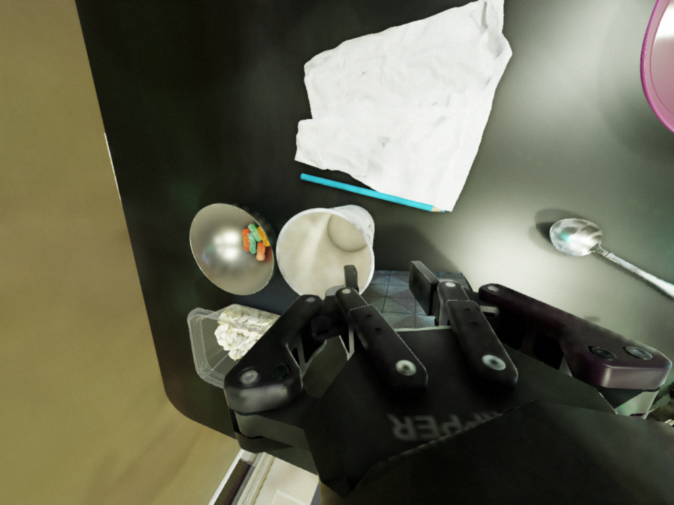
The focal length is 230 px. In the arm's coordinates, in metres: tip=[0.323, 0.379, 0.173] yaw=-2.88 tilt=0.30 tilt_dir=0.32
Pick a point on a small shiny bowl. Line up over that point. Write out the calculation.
Small shiny bowl: at (210, 228)
Where the gripper would land: (392, 229)
Error right in the image ≈ -0.245 m
Error up in the image ≈ 0.008 m
Image right, in the arm's axes = (cos(yaw), sin(yaw)) = (cos(-2.88), sin(-2.88)) = (-0.966, -0.259)
Image up, in the arm's axes = (-sin(yaw), cos(yaw)) = (0.259, -0.966)
Move = error right * image right + error up * image up = -0.245 * (-0.966, -0.259) + 0.008 * (0.259, -0.966) = (0.239, 0.056) m
Goal = tip + move = (0.323, 0.379) + (0.239, 0.056) = (0.562, 0.435) m
Distance to move = sqrt(0.239^2 + 0.056^2) = 0.245 m
Lined up before moving (within 0.02 m)? 0.245 >= 0.02, so no
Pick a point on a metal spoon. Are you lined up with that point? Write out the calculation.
Metal spoon: at (568, 230)
Where the gripper would land: (392, 229)
Error right in the image ≈ 0.173 m
Error up in the image ≈ 0.002 m
Image right, in the arm's axes = (cos(yaw), sin(yaw)) = (cos(-2.88), sin(-2.88)) = (-0.966, -0.259)
Image up, in the arm's axes = (-sin(yaw), cos(yaw)) = (0.259, -0.966)
Move = error right * image right + error up * image up = 0.173 * (-0.966, -0.259) + 0.002 * (0.259, -0.966) = (-0.167, -0.047) m
Goal = tip + move = (0.323, 0.379) + (-0.167, -0.047) = (0.156, 0.332) m
Distance to move = sqrt((-0.167)^2 + (-0.047)^2) = 0.173 m
Lined up (within 0.02 m)? 0.173 >= 0.02, so no
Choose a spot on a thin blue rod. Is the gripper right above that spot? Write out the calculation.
Thin blue rod: at (385, 197)
Where the gripper would land: (392, 229)
Error right in the image ≈ -0.008 m
Error up in the image ≈ 0.039 m
Image right, in the arm's axes = (cos(yaw), sin(yaw)) = (cos(-2.88), sin(-2.88)) = (-0.966, -0.259)
Image up, in the arm's axes = (-sin(yaw), cos(yaw)) = (0.259, -0.966)
Move = error right * image right + error up * image up = -0.008 * (-0.966, -0.259) + 0.039 * (0.259, -0.966) = (0.018, -0.036) m
Goal = tip + move = (0.323, 0.379) + (0.018, -0.036) = (0.341, 0.343) m
Distance to move = sqrt(0.018^2 + (-0.036)^2) = 0.040 m
Lined up (within 0.02 m)? 0.040 >= 0.02, so no
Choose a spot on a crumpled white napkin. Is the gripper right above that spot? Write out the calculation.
Crumpled white napkin: at (416, 106)
Where the gripper would land: (392, 229)
Error right in the image ≈ 0.021 m
Error up in the image ≈ 0.129 m
Image right, in the arm's axes = (cos(yaw), sin(yaw)) = (cos(-2.88), sin(-2.88)) = (-0.966, -0.259)
Image up, in the arm's axes = (-sin(yaw), cos(yaw)) = (0.259, -0.966)
Move = error right * image right + error up * image up = 0.021 * (-0.966, -0.259) + 0.129 * (0.259, -0.966) = (0.013, -0.130) m
Goal = tip + move = (0.323, 0.379) + (0.013, -0.130) = (0.336, 0.249) m
Distance to move = sqrt(0.013^2 + (-0.130)^2) = 0.131 m
Lined up (within 0.02 m)? 0.131 >= 0.02, so no
